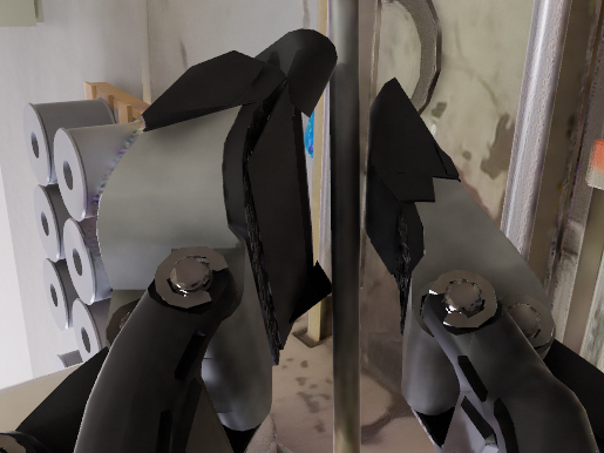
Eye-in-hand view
i need the depth for point [549, 328]
a. 13 centimeters b. 9 centimeters c. 26 centimeters d. 18 centimeters
b.
i need the depth for the dark rod near [343, 420]
a. 13 centimeters b. 6 centimeters
a.
i need the depth for point [480, 45]
a. 7 centimeters b. 27 centimeters c. 52 centimeters d. 14 centimeters
c.
i need the depth for point [583, 208]
a. 33 centimeters b. 47 centimeters c. 67 centimeters d. 24 centimeters
b.
